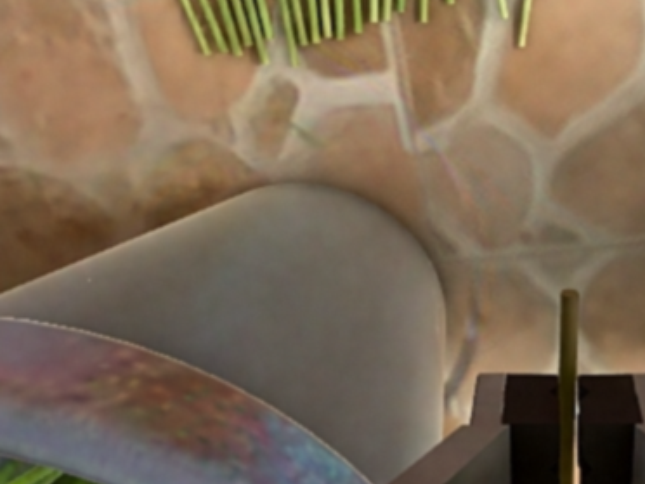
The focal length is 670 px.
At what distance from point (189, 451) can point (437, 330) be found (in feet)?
0.74

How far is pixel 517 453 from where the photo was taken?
105 millimetres

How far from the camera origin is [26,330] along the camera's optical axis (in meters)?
0.20

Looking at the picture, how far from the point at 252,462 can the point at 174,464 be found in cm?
1.7

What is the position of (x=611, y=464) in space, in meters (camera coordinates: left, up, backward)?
(-0.046, -0.036, -0.101)

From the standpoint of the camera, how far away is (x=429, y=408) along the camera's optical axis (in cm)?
30.2

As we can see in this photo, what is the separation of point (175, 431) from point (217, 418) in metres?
0.01

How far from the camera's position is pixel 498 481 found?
0.340 ft

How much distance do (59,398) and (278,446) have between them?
50mm

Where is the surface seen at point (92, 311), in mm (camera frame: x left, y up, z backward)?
(63, -21, -239)

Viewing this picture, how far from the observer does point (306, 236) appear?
1.115ft

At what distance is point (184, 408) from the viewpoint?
0.18 meters

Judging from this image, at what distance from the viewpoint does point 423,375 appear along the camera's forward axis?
12.35 inches

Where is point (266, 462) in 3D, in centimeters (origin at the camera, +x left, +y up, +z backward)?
(1.0, -5.4, -18.1)

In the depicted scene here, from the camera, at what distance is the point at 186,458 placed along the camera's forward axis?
17.4 cm

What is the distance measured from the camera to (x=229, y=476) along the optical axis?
17.4cm
